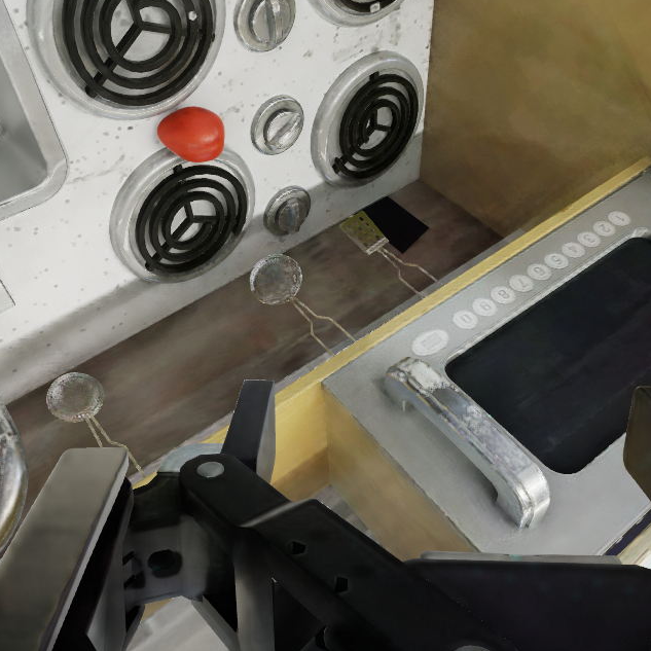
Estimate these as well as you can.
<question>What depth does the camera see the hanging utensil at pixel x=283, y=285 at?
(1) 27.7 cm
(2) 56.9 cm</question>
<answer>2</answer>
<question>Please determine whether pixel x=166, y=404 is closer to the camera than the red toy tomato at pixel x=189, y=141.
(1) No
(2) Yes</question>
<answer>1</answer>
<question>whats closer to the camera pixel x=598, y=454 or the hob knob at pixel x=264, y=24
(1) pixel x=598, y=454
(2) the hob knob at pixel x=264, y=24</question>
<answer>1</answer>
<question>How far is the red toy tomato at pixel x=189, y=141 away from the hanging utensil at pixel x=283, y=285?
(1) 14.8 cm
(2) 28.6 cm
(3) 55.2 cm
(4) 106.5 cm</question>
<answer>1</answer>
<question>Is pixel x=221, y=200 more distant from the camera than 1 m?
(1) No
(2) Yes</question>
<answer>1</answer>
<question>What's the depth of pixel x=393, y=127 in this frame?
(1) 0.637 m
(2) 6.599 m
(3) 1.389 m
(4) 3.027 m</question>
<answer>1</answer>
